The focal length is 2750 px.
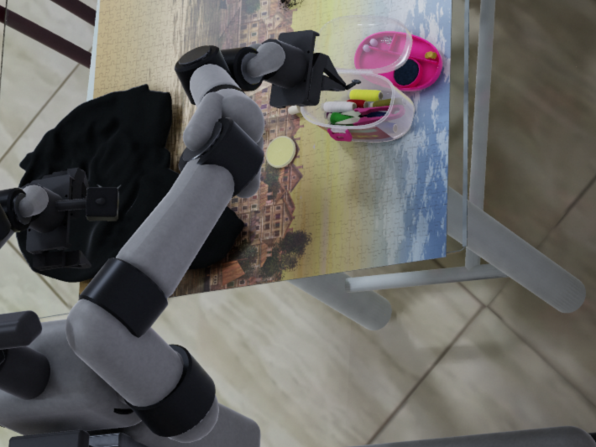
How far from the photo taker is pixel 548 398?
4398mm

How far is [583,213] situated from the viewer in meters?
4.47

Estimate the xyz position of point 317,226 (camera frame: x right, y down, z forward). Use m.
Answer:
(0.027, 0.005, 3.786)

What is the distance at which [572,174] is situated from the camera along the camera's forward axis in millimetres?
4508

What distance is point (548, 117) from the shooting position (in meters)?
4.57

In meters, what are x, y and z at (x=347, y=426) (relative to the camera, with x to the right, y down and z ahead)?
(0.083, 0.338, 4.571)

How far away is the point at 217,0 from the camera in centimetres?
400.3

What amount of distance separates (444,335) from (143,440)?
4.056 ft

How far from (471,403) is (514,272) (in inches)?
12.18

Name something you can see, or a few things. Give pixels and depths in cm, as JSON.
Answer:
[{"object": "pale yellow disc", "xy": [284, 145], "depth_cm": 385.3}]

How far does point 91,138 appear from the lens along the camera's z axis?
398.4 centimetres

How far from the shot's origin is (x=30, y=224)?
367.0cm

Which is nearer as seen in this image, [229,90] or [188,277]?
[229,90]

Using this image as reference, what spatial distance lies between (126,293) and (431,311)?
1.46 m

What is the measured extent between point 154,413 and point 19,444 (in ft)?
0.63

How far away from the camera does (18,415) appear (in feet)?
10.90

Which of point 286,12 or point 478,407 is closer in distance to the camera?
point 286,12
